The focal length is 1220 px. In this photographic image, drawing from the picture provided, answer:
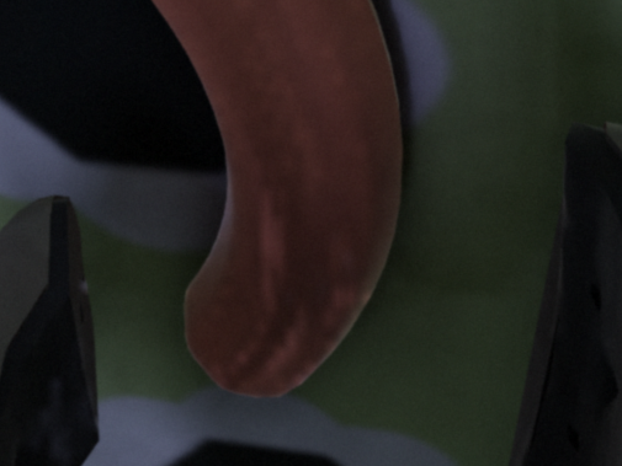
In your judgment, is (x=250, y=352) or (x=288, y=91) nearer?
(x=288, y=91)

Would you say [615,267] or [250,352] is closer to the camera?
[615,267]

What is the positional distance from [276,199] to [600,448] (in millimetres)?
40

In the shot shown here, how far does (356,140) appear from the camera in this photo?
4.62 inches

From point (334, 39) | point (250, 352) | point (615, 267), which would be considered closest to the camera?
point (615, 267)

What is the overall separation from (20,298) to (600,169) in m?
0.051

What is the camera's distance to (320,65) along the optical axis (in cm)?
11.1

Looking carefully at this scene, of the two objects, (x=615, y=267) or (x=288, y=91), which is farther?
(x=288, y=91)

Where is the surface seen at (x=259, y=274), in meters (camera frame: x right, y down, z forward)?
(-0.006, 0.004, 0.131)

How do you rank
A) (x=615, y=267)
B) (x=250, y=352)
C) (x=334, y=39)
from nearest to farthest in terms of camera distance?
(x=615, y=267)
(x=334, y=39)
(x=250, y=352)

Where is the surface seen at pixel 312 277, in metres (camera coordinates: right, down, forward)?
(0.000, 0.005, 0.129)

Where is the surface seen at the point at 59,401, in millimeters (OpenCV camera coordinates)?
(-23, 15, 112)

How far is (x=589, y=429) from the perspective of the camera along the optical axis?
10.3 cm

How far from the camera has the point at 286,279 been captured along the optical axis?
129 mm

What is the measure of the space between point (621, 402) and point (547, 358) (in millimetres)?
21

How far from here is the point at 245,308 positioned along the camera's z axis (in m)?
0.136

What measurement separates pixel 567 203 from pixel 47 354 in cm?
4.6

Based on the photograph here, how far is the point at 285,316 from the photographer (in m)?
0.134

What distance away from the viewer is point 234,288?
0.444 feet

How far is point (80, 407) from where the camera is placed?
0.380 ft

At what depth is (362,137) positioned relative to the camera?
118 mm
